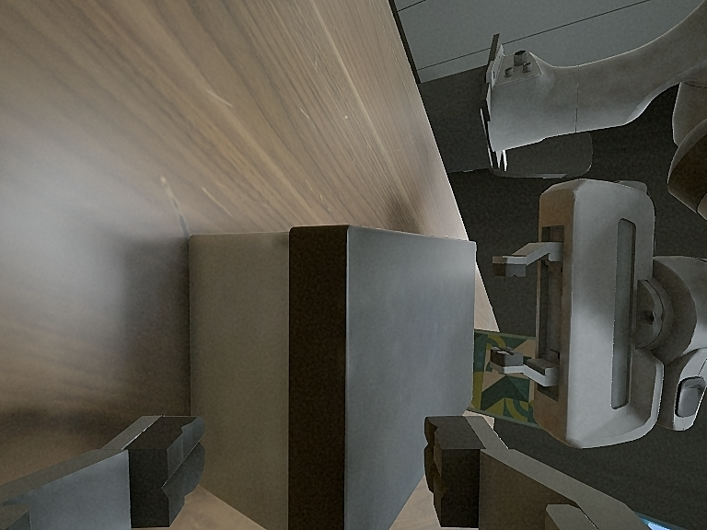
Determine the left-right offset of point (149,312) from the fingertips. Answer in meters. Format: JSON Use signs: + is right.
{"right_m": -0.068}
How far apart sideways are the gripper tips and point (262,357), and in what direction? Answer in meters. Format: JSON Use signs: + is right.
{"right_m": -0.022}
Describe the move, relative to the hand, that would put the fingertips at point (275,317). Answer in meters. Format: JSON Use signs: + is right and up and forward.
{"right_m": -0.016, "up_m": 0.028, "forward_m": 0.024}
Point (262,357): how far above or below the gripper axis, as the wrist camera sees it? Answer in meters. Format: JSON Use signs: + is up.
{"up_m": 0.013}
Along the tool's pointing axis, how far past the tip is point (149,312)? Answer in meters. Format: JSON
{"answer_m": 0.039}
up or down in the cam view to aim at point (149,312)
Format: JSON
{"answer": "up"}
